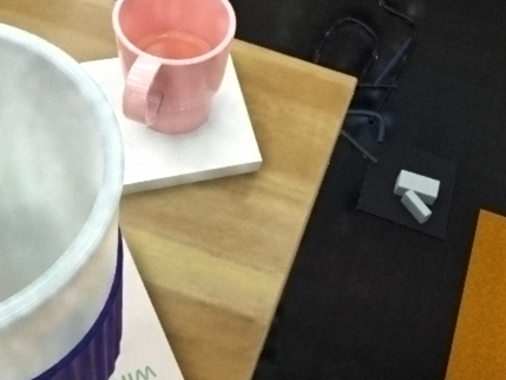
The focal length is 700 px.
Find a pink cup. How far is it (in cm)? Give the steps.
Location: (156, 53)
Opposite edges: (119, 54), (228, 54)
Size in the image = 228 - 119 = 109 px
Actual size ≈ 5.5 cm
Depth = focal length × actual size / size in the image = 700 × 5.5 / 109 = 35.3 cm
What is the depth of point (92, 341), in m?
0.187
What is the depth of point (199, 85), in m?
0.360
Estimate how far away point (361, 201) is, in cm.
127.3
